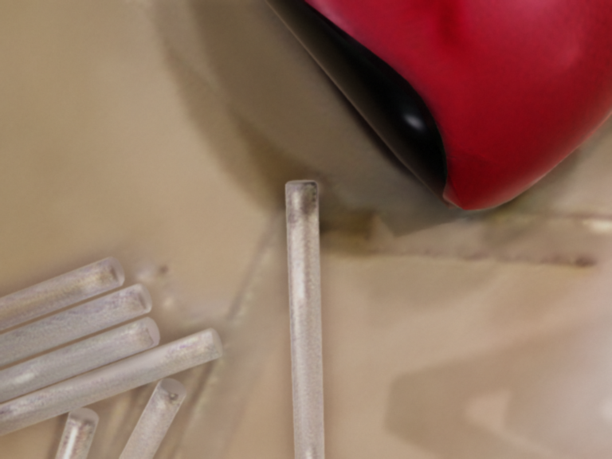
Estimate the true distance between the thin translucent rod seen at 303,205 and point 16,399. In inches, please. 3.2 inches.
farther from camera: the thin translucent rod seen at 303,205 or point 362,61? The thin translucent rod seen at 303,205.
Work out whether point 16,399 or point 394,17 is the more distant one. Point 16,399.
Where along the depth axis is point 292,224, counting from the camera (inches)? 4.7 inches.
is point 468,119 further away than 1.5 inches from cam Yes.
How far is point 503,107 away from point 362,61 (inches)? 1.0 inches.
